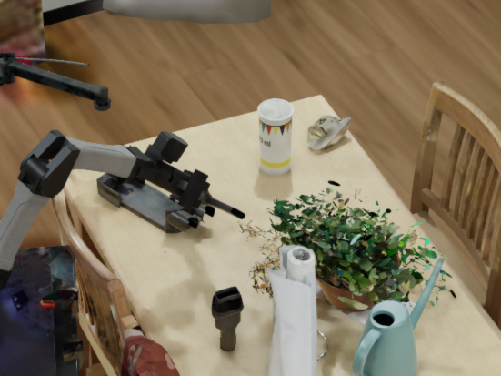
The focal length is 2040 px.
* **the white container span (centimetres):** 19
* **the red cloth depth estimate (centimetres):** 445
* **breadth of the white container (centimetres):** 8
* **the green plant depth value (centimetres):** 462
